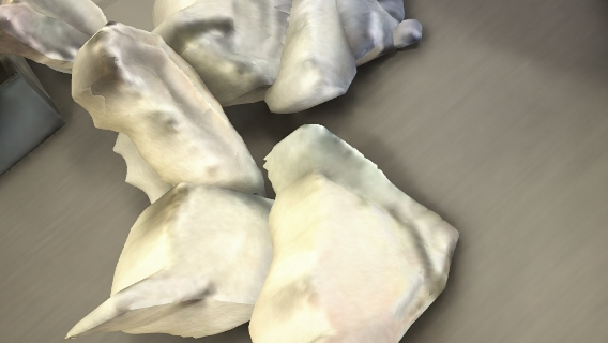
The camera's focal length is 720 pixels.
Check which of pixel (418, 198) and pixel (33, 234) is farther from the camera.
Pixel (33, 234) is more distant.
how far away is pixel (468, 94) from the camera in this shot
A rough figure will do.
0.33 m, roughly.
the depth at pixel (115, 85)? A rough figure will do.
Close to 0.29 m.
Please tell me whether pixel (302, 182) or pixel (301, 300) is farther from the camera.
It would be pixel (302, 182).
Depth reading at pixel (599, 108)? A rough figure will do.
Somewhere near 0.29 m.
